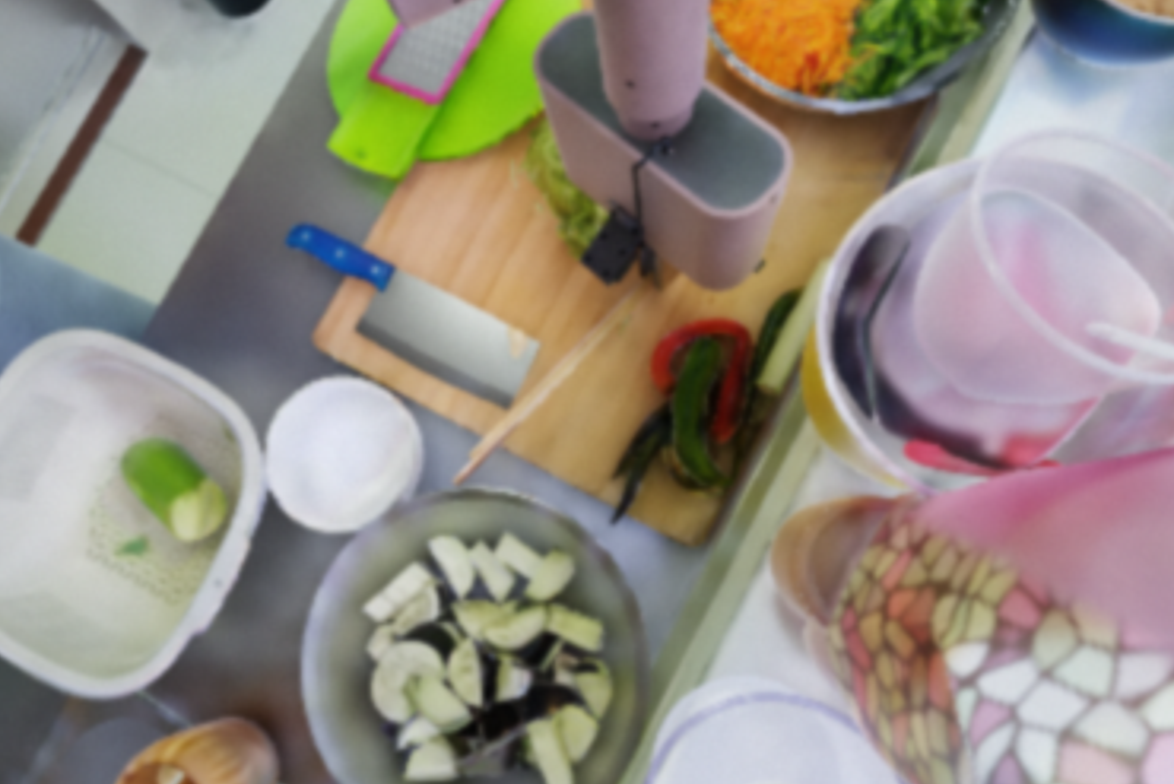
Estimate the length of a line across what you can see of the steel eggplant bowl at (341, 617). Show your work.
Physical size ≈ 26.7 cm
Opposite edges: (301, 671), (649, 671)
Size in pixels = 649 - 301 = 348 px
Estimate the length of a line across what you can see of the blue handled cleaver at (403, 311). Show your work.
Physical size ≈ 7.0 cm
Opposite edges: (384, 349), (420, 279)
Size in pixels = √((420 - 384)² + (349 - 279)²) = 79 px
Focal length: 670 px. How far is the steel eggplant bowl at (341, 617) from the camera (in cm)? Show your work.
Depth = focal length × physical size / size in pixels = 670 × 26.7 / 348 = 51.4 cm
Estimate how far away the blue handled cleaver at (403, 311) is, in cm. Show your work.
Depth = focal length × physical size / size in pixels = 670 × 7.0 / 79 = 59.4 cm
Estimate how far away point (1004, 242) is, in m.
0.304
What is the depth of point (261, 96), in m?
1.523
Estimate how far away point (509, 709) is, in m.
0.517
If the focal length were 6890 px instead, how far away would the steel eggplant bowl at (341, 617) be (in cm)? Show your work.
Depth = focal length × physical size / size in pixels = 6890 × 26.7 / 348 = 528.6 cm
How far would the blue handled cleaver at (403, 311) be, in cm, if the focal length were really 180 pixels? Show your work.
Depth = focal length × physical size / size in pixels = 180 × 7.0 / 79 = 15.9 cm
